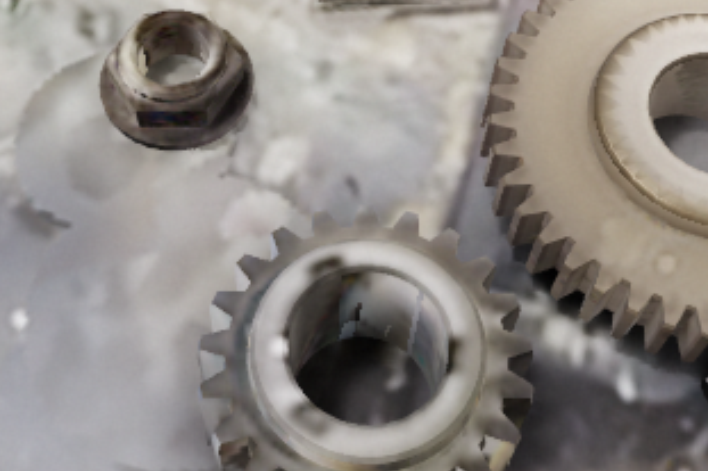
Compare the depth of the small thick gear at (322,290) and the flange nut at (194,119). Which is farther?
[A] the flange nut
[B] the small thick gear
A
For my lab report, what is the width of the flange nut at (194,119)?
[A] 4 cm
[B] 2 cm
B
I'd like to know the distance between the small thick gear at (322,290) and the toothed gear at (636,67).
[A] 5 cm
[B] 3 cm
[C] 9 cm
A
